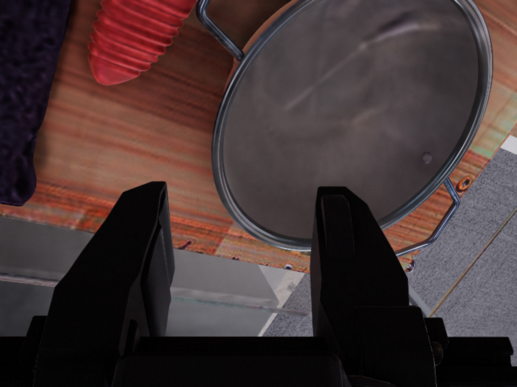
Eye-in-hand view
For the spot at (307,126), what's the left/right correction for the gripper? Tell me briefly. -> It's 2 centimetres right.
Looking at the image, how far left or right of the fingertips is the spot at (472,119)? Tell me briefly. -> Just about 8 centimetres right.
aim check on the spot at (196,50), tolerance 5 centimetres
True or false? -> true
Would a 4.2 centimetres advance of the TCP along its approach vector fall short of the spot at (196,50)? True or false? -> true
